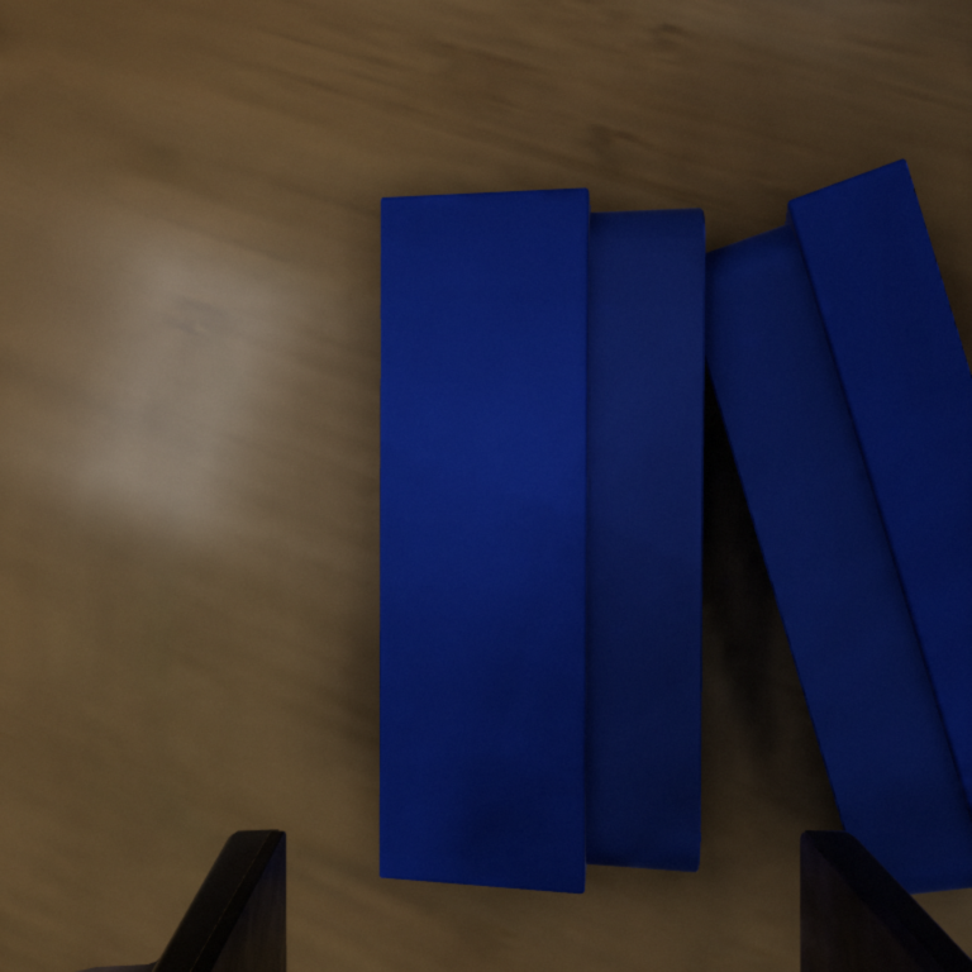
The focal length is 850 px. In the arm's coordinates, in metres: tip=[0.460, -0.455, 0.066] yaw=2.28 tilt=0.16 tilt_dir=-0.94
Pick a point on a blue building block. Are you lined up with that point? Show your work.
Blue building block: at (552, 619)
Going straight down, the gripper lands at: (554, 806)
Gap right in the picture ≈ 0.000 m
Gap up in the picture ≈ 0.033 m
Picture right, in the arm's axes = (cos(yaw), sin(yaw)) = (cos(2.28), sin(2.28)) = (-0.651, 0.759)
Picture up, in the arm's axes = (-sin(yaw), cos(yaw)) = (-0.759, -0.651)
Move = gap right × picture right + gap up × picture up = 0.000 × (-0.651, 0.759) + 0.033 × (-0.759, -0.651) = (-0.025, -0.021) m
Target = tip + move = (0.460, -0.455) + (-0.025, -0.021) = (0.435, -0.476) m
Length of the move = √((-0.025)² + (-0.021)²) = 0.033 m
Lined up (within 0.02 m)? 0.033 ≥ 0.02, so no
